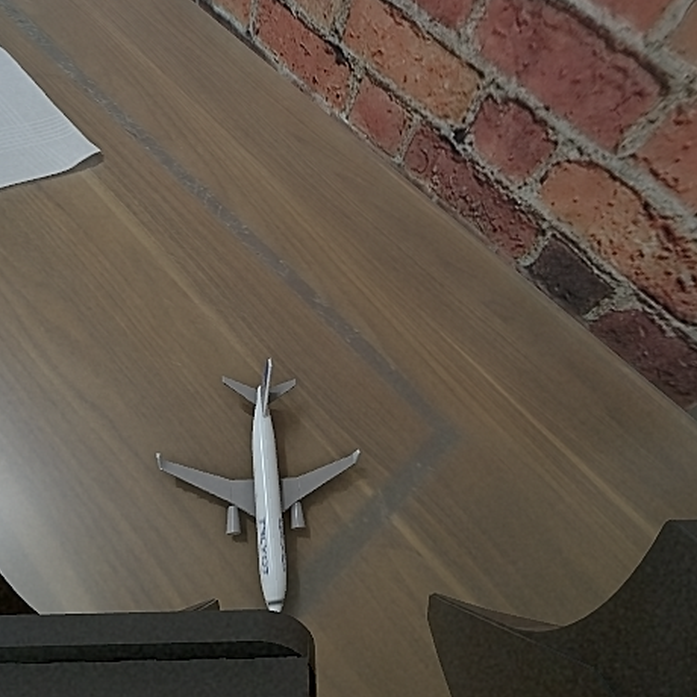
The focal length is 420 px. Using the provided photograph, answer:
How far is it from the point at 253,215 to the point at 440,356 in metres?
0.228

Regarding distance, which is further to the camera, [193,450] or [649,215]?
[649,215]

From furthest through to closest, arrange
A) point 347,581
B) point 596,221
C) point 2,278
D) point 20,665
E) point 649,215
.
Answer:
point 596,221, point 649,215, point 2,278, point 347,581, point 20,665

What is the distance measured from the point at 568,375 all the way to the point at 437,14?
39.1 cm

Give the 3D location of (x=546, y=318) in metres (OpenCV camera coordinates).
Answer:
(0.214, -0.029, 0.484)

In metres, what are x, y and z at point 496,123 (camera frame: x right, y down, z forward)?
(0.149, -0.230, 0.467)

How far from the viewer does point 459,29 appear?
454 millimetres

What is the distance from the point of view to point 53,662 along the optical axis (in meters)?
0.032

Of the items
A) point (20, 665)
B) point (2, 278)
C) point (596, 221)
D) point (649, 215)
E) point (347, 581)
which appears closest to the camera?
point (20, 665)

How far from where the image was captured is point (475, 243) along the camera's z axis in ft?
1.727

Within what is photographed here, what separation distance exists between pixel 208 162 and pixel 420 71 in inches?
10.09

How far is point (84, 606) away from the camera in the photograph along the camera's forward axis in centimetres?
19.7

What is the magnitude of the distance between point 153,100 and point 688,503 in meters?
0.676

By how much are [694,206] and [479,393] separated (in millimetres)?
238

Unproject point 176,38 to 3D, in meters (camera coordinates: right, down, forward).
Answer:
(-0.235, -0.412, 0.577)

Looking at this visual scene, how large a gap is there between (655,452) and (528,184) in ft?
0.967

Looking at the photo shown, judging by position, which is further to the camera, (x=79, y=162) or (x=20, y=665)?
(x=79, y=162)

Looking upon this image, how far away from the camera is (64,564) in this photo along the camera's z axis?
204 millimetres

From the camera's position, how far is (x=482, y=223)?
0.528 metres

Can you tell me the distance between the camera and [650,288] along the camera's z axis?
0.438 metres

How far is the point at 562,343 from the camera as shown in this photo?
1.538 ft

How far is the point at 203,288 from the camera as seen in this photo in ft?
1.133

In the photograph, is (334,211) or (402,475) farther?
(334,211)
